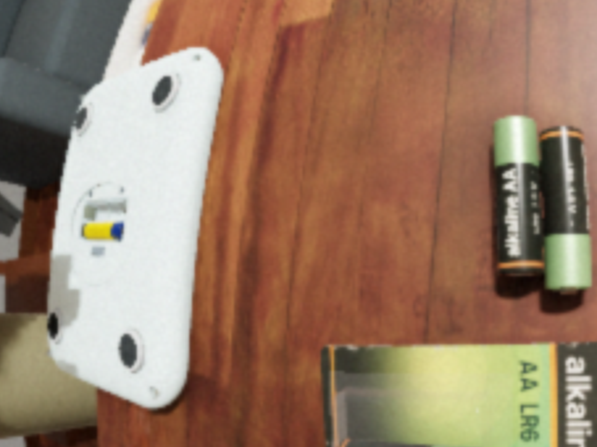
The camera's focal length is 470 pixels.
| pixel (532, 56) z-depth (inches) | 5.6 |
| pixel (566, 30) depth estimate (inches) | 5.4 |
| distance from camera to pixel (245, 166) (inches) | 8.2 |
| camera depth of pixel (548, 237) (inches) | 4.7 |
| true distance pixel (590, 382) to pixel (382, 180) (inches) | 3.9 |
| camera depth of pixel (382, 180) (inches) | 6.6 |
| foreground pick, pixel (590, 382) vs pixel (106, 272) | pixel (590, 382) |
